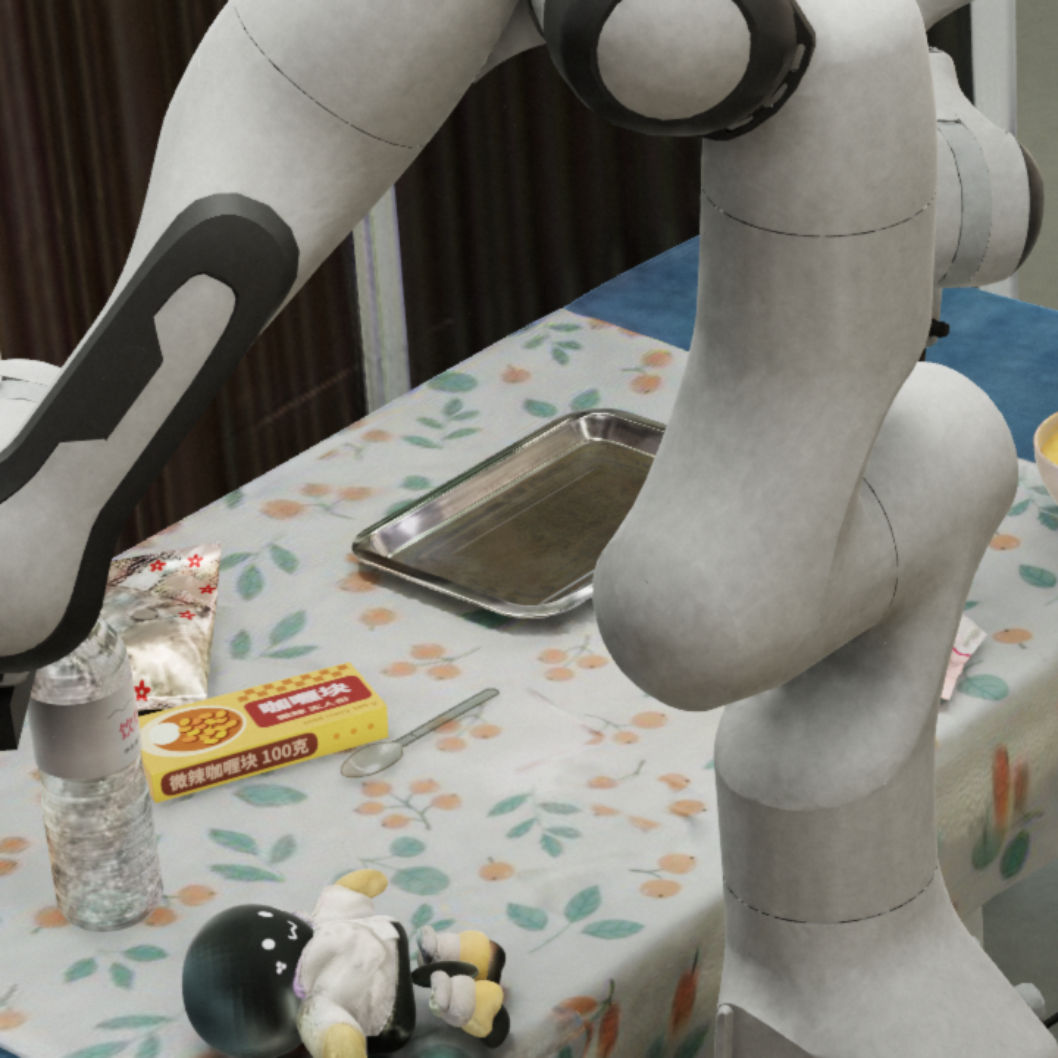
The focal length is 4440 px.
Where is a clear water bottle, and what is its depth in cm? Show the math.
Position in the image: (81, 778)
Endpoints: (39, 784), (143, 768)
Size in pixels = √((143 - 39)² + (784 - 768)²) = 105 px
Real size ≈ 5.9 cm
Distance = focal length · real size / size in pixels = 4440 · 5.9 / 105 = 249.5 cm
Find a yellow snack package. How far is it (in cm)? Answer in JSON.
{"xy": [325, 714], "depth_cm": 267.8}
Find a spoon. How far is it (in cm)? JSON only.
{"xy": [376, 753], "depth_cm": 267.3}
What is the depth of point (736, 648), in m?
2.075
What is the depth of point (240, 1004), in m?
2.352
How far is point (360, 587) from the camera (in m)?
2.863
